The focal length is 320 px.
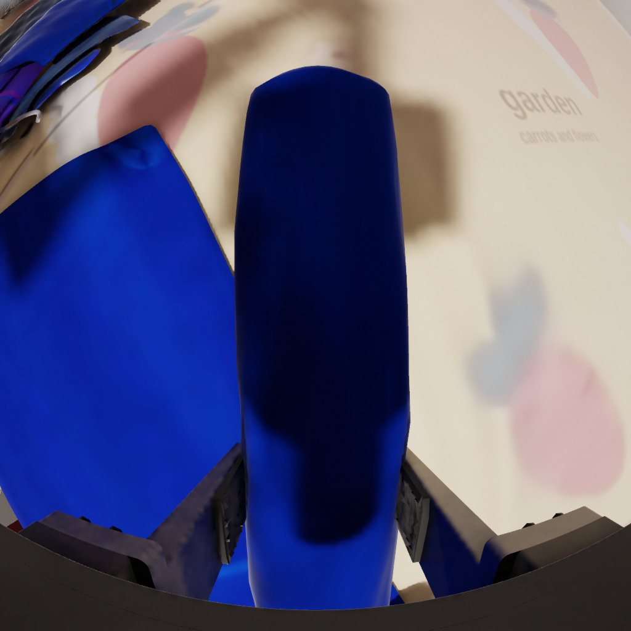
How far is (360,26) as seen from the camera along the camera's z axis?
223 millimetres

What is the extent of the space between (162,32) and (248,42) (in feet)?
0.36

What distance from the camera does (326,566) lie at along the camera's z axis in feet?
0.28

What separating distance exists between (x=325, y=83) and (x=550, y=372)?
10.02 inches

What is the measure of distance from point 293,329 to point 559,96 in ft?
1.43

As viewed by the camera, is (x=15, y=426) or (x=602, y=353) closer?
(x=15, y=426)

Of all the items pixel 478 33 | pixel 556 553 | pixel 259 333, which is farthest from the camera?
pixel 478 33

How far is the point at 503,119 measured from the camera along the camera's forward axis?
222mm

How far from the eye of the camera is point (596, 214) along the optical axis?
0.23 m

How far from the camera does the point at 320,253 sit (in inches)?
3.46

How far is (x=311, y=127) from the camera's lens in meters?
0.09

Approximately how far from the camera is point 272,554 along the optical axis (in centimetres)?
8.8

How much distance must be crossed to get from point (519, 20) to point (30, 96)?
63.3 cm

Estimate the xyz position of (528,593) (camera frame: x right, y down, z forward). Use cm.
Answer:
(2.7, 3.5, 2.4)

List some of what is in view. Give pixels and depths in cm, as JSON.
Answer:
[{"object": "rolled blue towel", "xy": [344, 215], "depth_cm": 9.0}]

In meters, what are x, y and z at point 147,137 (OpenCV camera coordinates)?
(-0.129, -0.137, 0.200)

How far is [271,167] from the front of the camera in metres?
0.10

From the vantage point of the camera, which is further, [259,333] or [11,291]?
[11,291]
